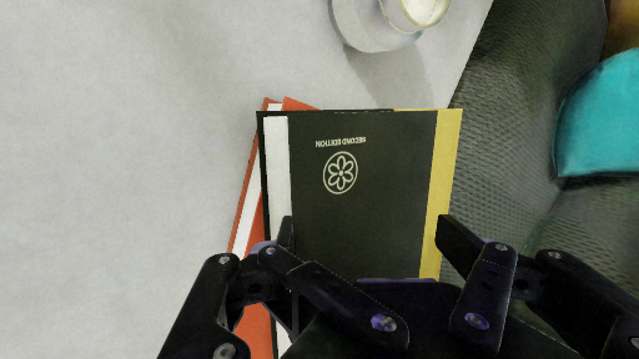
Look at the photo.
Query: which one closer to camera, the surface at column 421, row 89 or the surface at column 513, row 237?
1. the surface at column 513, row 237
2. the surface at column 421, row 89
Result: 2. the surface at column 421, row 89
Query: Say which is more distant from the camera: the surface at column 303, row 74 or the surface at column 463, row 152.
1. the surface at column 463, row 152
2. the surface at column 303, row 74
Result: 1. the surface at column 463, row 152
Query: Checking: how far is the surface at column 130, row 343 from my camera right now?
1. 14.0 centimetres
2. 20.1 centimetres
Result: 2. 20.1 centimetres
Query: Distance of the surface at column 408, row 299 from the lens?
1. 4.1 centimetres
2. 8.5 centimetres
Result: 2. 8.5 centimetres
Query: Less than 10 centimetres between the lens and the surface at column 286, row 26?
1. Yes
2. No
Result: 2. No
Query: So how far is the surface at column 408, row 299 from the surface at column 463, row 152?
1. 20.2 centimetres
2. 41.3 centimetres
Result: 2. 41.3 centimetres
